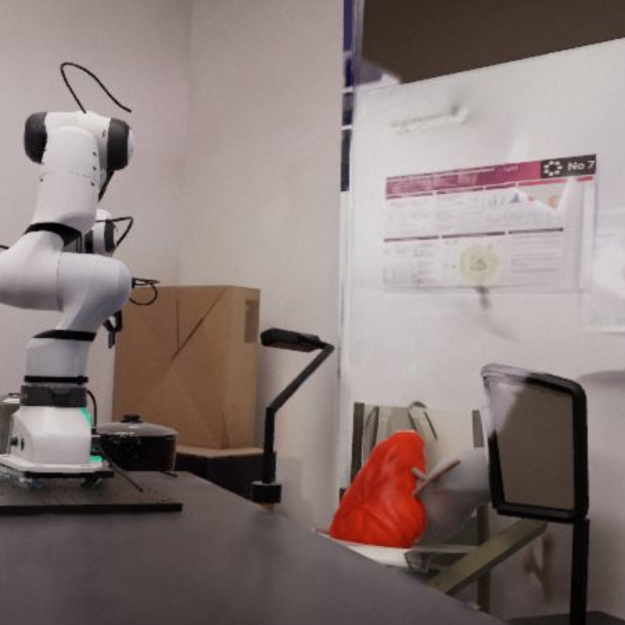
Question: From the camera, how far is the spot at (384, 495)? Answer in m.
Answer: 2.30 m

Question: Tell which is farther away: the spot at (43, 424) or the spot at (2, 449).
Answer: The spot at (2, 449)

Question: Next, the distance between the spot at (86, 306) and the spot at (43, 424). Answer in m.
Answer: 0.22 m

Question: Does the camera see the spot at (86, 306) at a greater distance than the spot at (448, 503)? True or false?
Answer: False

